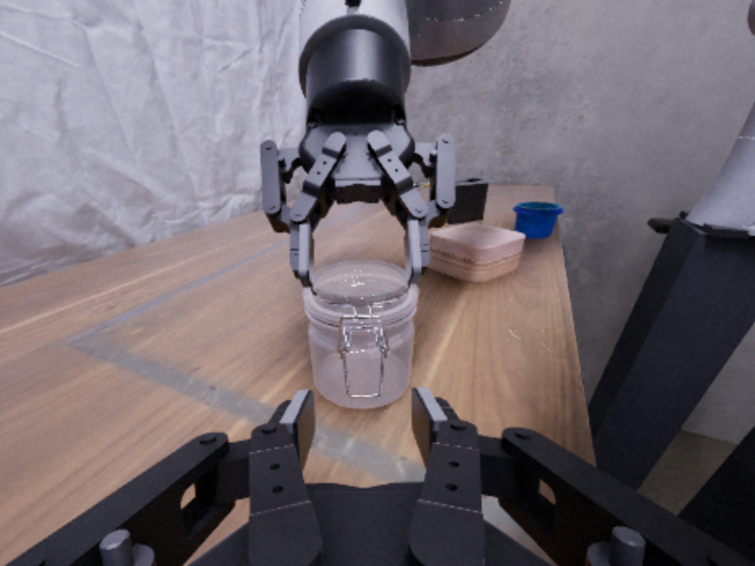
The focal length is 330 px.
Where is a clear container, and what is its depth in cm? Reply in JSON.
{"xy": [373, 304], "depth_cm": 19.8}
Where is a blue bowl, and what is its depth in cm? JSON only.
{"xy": [539, 223], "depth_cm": 57.5}
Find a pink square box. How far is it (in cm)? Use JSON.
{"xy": [464, 243], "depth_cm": 41.5}
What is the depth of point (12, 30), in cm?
42.5
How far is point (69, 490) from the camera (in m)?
0.193
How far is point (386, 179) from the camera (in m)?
0.224
